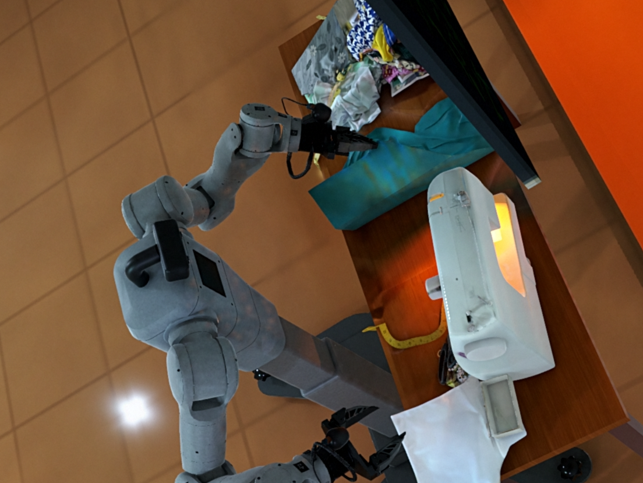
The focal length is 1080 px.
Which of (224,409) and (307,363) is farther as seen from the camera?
(307,363)

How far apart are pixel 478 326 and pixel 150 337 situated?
636 mm

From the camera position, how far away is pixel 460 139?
2.48 m

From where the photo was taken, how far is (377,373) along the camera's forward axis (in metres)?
2.86

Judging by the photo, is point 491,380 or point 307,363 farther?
point 307,363

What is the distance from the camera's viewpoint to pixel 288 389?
3362mm

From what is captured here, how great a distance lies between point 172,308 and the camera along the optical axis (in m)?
2.07

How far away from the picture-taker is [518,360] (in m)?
2.10

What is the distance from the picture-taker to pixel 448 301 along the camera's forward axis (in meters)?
2.01

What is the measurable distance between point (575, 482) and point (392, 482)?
530 millimetres

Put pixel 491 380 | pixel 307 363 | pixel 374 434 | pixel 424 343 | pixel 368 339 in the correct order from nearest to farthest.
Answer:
pixel 491 380 < pixel 424 343 < pixel 307 363 < pixel 374 434 < pixel 368 339

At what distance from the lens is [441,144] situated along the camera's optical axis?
2500mm

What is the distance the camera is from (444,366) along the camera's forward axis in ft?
7.44

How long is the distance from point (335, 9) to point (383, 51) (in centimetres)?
28.5

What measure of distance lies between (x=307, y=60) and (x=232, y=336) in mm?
887

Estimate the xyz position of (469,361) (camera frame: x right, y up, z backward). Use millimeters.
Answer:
(286, -233, -2082)

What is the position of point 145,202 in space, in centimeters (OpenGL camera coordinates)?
(-36.3, 8.0, -223.7)

